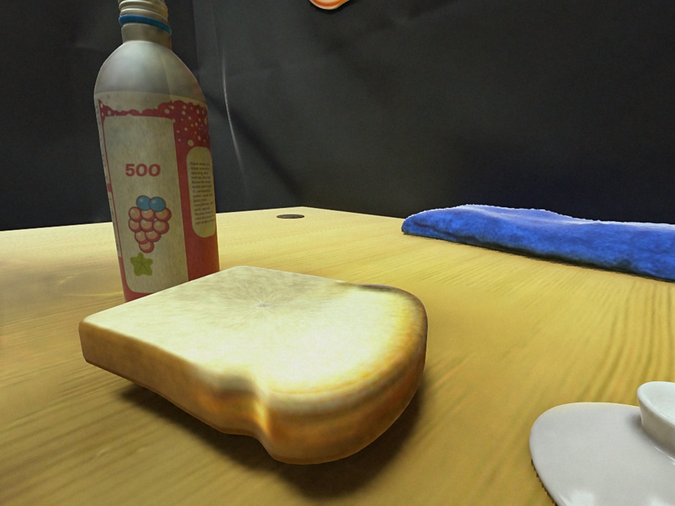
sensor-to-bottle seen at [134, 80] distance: 19.1 cm
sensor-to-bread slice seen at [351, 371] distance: 9.3 cm
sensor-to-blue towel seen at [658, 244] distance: 30.8 cm
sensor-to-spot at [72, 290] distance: 26.4 cm
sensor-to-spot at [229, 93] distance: 89.1 cm
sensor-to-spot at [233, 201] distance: 102.1 cm
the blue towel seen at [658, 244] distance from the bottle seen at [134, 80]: 43.5 cm
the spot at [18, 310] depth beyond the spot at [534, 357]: 5.3 cm
